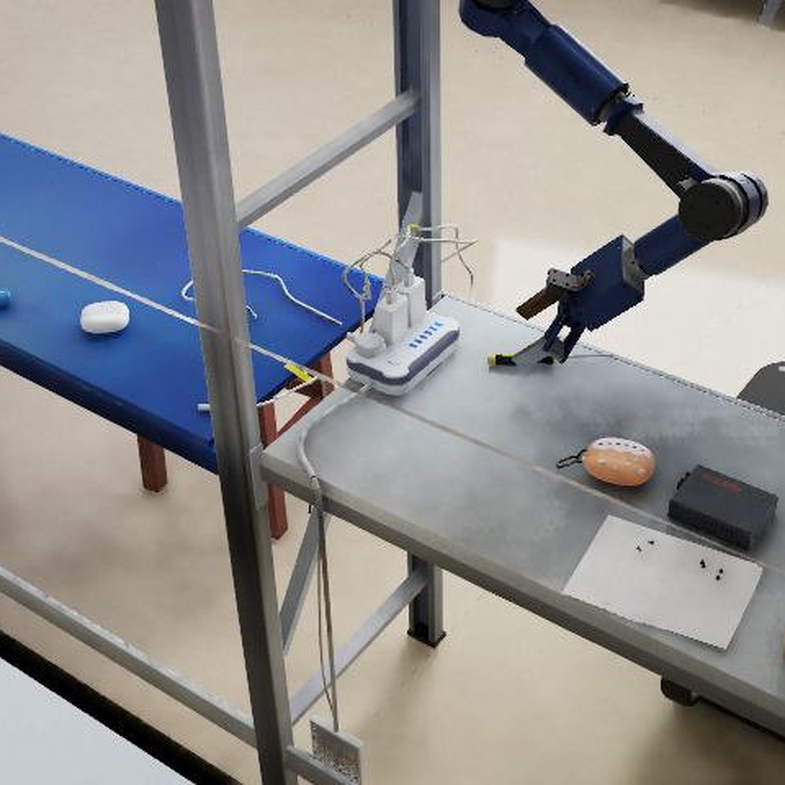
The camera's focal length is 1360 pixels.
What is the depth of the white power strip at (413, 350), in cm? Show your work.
Actual size ≈ 15.1 cm
Endpoints: (357, 380), (459, 328)
Size in the image = √((459 − 357)² + (380 − 328)²) = 114 px
Distance = focal length × actual size ÷ size in the image = 1360 × 15.1 ÷ 114 = 180.1 cm
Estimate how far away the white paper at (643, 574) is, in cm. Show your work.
Actual size ≈ 17.3 cm
Endpoints: (584, 555), (745, 609)
Size in the image = √((745 − 584)² + (609 − 555)²) = 170 px
Distance = focal length × actual size ÷ size in the image = 1360 × 17.3 ÷ 170 = 138.4 cm
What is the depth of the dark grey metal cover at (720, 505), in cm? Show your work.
Actual size ≈ 9.3 cm
Endpoints: (679, 488), (760, 522)
Size in the image = √((760 − 679)² + (522 − 488)²) = 88 px
Distance = focal length × actual size ÷ size in the image = 1360 × 9.3 ÷ 88 = 143.7 cm
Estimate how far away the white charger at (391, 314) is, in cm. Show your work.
Actual size ≈ 7.8 cm
Endpoints: (391, 284), (391, 345)
Size in the image = 345 − 284 = 61 px
Distance = focal length × actual size ÷ size in the image = 1360 × 7.8 ÷ 61 = 173.9 cm
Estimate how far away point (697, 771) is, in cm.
207.0
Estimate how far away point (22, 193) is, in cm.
212.9
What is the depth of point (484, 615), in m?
2.33
